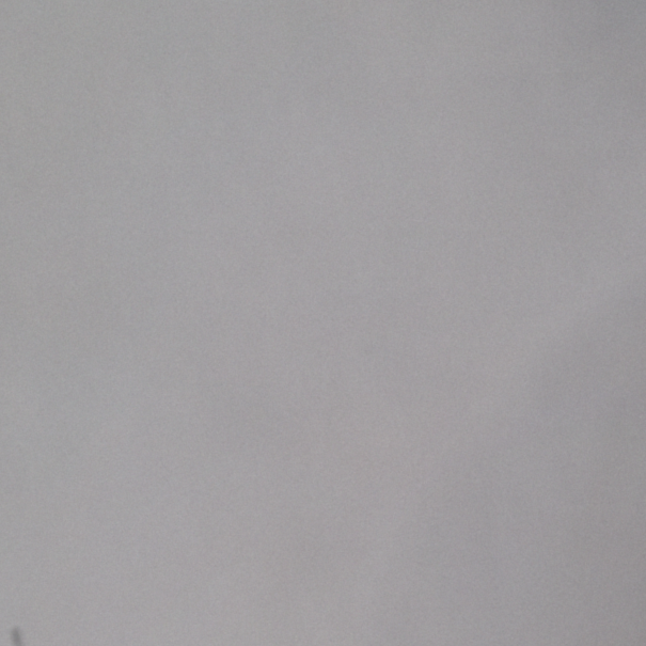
[request] The point at (637, 385) is how far from the camera in m? No need to be exact. Answer in a sentence.
[reply] I'd estimate 0.19 m.
[request] Depth estimate for the point at (371, 548), please. In m, please. No need to be exact. Tell me briefly.
[reply] Depth: 0.19 m.
[request] The point at (515, 547) is less than 0.11 m from camera, true?
[reply] No.
[request] What's the z-distance of the point at (562, 28) from the camera in m? No need to be exact. Answer in a sentence.
[reply] It's about 0.20 m away.
